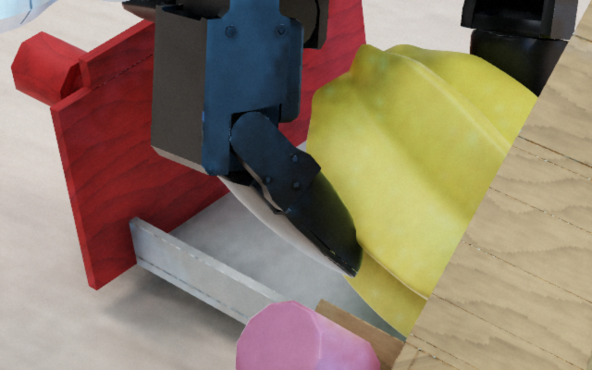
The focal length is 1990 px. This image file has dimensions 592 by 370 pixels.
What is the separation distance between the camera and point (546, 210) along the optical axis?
400 mm

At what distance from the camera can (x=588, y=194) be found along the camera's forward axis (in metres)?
0.396

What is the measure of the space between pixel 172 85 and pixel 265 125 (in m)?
0.024

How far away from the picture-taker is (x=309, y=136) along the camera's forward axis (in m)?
0.496

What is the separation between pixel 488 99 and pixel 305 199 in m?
0.062

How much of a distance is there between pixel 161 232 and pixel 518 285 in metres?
0.172

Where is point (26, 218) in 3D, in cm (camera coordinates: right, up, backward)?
(-8.1, -1.0, -60.0)

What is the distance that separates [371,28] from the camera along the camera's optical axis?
0.667m

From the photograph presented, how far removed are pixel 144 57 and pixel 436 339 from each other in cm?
16.4

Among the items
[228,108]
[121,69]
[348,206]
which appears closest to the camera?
[228,108]

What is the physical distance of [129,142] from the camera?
0.544 meters

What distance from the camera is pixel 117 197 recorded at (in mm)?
548

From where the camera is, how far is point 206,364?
536 mm

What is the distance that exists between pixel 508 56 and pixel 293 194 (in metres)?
0.081

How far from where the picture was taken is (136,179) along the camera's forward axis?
55.2 cm

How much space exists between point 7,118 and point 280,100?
0.211m

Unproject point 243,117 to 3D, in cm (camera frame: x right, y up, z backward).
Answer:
(-1.2, 1.5, -45.1)

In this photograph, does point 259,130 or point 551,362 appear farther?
point 259,130

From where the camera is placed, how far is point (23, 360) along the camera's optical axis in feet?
1.792

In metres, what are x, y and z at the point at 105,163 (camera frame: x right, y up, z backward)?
(-0.052, 0.006, -0.541)

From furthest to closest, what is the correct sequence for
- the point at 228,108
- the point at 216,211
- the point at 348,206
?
the point at 216,211, the point at 348,206, the point at 228,108

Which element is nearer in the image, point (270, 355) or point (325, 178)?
point (270, 355)

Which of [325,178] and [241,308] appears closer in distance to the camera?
[325,178]
